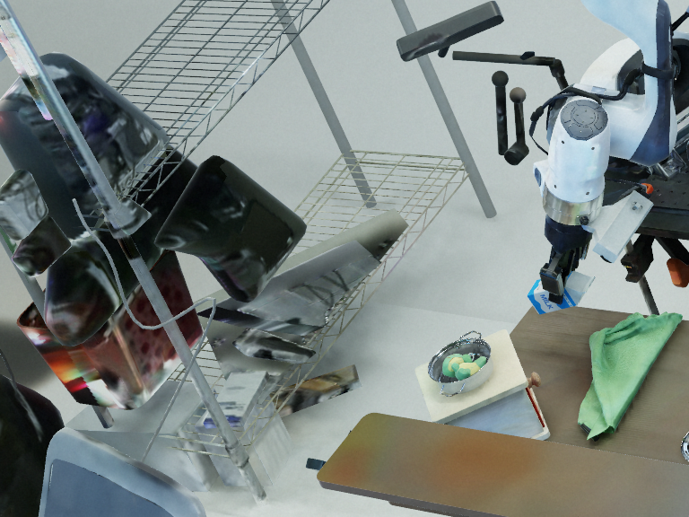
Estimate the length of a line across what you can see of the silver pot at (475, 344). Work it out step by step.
True size ≈ 9.6 cm
Opposite edges: (436, 382), (490, 348)
Size in the image = √((490 − 436)² + (382 − 348)²) = 64 px
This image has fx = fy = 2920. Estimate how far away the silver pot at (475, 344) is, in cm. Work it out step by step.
Distance = focal length × true size ÷ size in the image = 2920 × 9.6 ÷ 64 = 438.0 cm
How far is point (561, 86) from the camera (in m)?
4.665
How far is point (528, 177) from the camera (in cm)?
624.7
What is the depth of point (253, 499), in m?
5.669
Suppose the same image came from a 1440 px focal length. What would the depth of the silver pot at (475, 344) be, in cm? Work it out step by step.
Distance = focal length × true size ÷ size in the image = 1440 × 9.6 ÷ 64 = 216.0 cm
